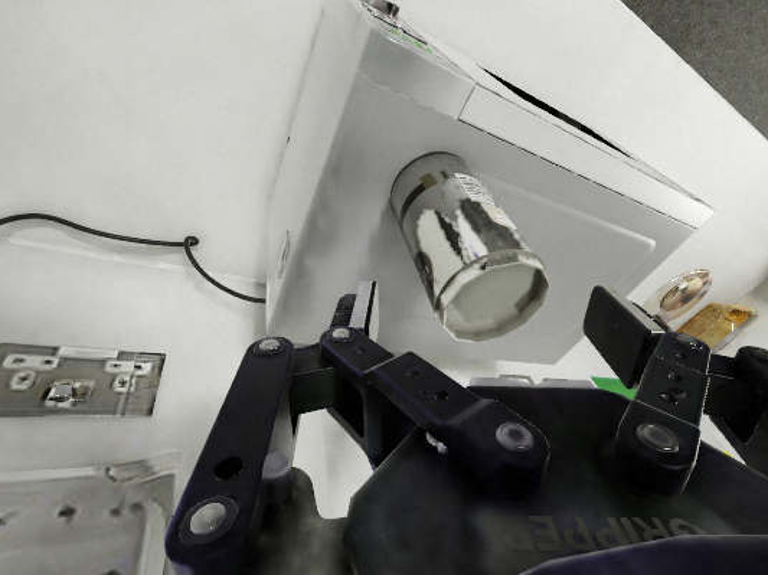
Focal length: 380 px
Input: What is the fingertip distance to the cylindrical container at (456, 237)?
[a] 4.2 inches [b] 2.6 inches [c] 1.6 inches [d] 1.0 inches
Output: [b]
Input: Where's pixel (420, 231) relative to the claw, left or right?
[a] left [b] right
Output: [a]
Input: How far is pixel (470, 139) from me, looking through this camera?
[a] 18.4 inches [b] 29.3 inches [c] 11.6 inches [d] 46.5 inches
Output: [c]
Input: In the wrist-mounted camera's picture, how far above or below the tool's aim does pixel (470, 139) appear?
[a] 2.0 inches down [b] 2.0 inches up
Output: [b]
